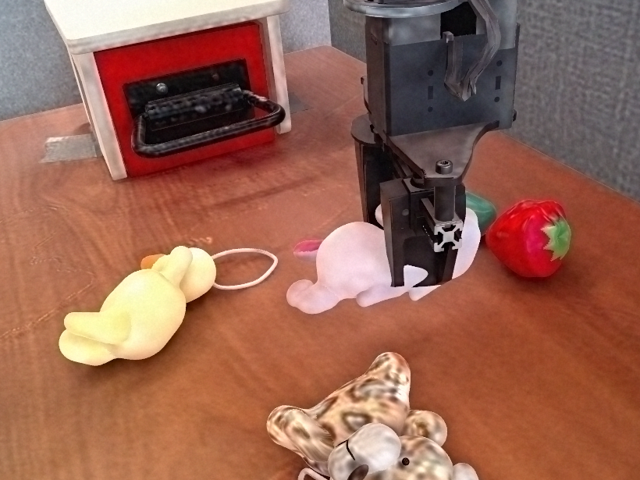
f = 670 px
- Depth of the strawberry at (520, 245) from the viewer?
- 31.8 cm.
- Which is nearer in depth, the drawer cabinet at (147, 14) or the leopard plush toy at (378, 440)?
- The leopard plush toy.
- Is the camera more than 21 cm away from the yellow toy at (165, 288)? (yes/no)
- Yes.
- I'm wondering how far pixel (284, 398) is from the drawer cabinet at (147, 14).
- 28.9 cm.
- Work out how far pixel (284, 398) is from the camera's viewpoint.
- 28.6 cm.
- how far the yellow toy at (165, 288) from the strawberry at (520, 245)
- 16.7 cm.
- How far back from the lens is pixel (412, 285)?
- 26.8 cm.
